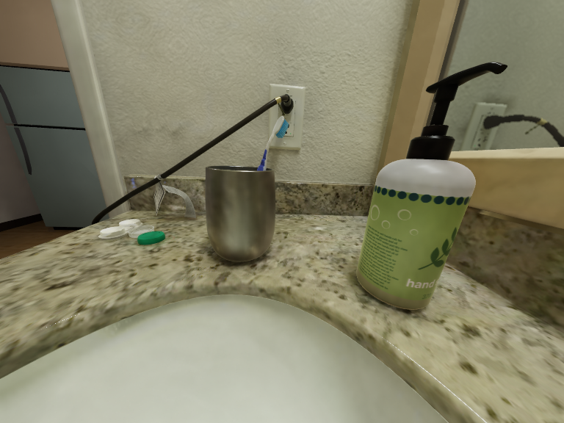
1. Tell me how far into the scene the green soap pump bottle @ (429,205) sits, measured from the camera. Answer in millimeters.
121 millimeters.
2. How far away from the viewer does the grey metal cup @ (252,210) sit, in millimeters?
178 millimeters.
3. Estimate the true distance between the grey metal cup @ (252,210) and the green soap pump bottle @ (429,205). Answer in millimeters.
148 millimeters.
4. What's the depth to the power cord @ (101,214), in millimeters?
303 millimeters.
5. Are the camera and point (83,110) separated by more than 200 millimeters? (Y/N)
Y.
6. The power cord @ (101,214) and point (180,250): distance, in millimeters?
208 millimeters.
